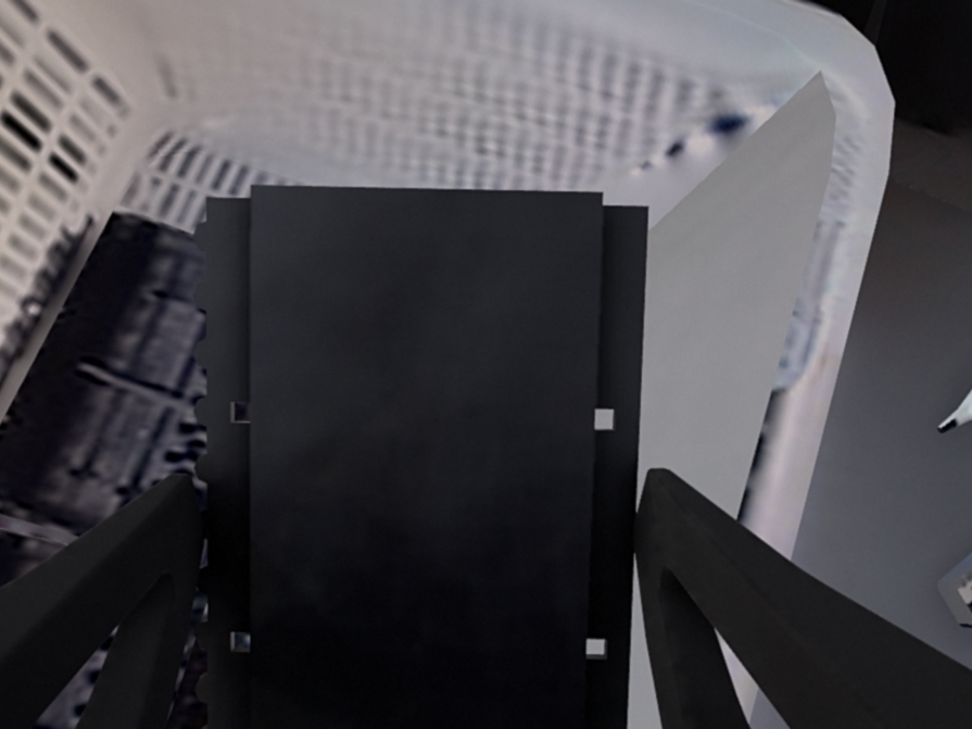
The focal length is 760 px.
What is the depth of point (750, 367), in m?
0.20
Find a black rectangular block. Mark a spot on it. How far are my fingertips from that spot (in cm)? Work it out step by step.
Where the fingertips would meet: at (417, 501), depth ≈ 11.7 cm
Black rectangular block: at (457, 607), depth ≈ 11.2 cm
Ahead = object depth − fingertip depth = 11.2 − 11.7 = -0.5 cm
Right of the fingertips ≈ 0.6 cm
Down from the fingertips ≈ 1.5 cm
Distance = √(ahead² + right² + down²) = √((-0.5)² + 0.6² + 1.5²) = 1.7 cm
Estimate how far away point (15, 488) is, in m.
0.28
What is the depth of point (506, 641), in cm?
11.2
